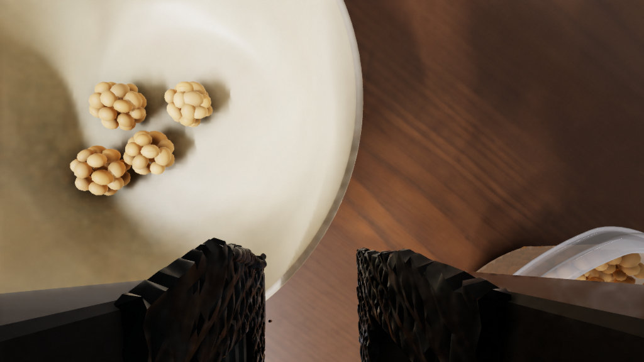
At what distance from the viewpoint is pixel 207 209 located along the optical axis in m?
0.163

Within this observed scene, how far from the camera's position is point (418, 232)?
8.26 inches

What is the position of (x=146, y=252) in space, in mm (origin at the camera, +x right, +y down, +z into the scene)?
(-86, 35, 155)

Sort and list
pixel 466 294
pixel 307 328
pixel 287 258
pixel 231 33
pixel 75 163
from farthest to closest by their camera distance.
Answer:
pixel 307 328, pixel 231 33, pixel 75 163, pixel 287 258, pixel 466 294

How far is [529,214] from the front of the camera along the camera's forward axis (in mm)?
214

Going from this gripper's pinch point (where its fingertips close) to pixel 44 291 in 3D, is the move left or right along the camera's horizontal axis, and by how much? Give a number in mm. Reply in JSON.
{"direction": "left", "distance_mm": 25}

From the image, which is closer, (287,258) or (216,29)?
(287,258)

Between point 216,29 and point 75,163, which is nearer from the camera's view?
point 75,163

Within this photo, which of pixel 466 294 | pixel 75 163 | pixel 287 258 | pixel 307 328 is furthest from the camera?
pixel 307 328

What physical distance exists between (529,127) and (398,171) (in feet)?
0.313

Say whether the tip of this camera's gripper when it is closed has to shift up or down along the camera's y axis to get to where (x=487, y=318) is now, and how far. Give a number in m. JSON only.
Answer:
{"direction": "up", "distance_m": 0.020}

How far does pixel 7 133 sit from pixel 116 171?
5.2cm

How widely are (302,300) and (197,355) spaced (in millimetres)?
181

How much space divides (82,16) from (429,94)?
197 millimetres

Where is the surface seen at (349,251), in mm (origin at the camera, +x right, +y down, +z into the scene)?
(18, 46, 207)

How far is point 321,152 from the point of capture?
0.143 meters

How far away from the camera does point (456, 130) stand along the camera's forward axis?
0.697 feet

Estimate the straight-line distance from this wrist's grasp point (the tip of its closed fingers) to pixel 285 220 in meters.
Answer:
0.064

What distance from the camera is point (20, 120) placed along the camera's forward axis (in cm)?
14.7

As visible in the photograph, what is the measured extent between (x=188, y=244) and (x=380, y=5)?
190 millimetres

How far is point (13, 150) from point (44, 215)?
1.29 inches

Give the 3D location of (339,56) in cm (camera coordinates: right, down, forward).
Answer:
(0.7, -4.5, 11.5)

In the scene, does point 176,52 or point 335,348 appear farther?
point 335,348

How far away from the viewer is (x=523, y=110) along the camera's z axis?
0.215m

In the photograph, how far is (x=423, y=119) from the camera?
212 mm

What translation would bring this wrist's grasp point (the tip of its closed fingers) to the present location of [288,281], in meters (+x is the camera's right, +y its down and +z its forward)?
(-0.020, 0.035, 0.120)

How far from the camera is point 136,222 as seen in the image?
0.160 metres
